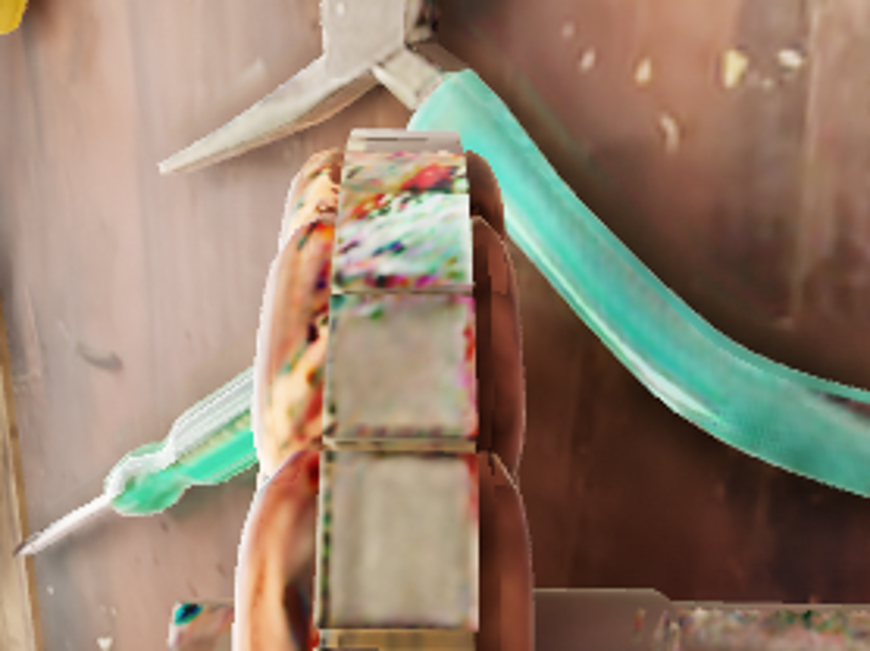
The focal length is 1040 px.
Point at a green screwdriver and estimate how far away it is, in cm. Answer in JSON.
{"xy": [151, 483], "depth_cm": 22.9}
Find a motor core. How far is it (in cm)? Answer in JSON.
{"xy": [342, 640], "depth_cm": 7.8}
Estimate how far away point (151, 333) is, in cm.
23.3
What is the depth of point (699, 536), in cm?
17.2
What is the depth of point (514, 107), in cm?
16.8
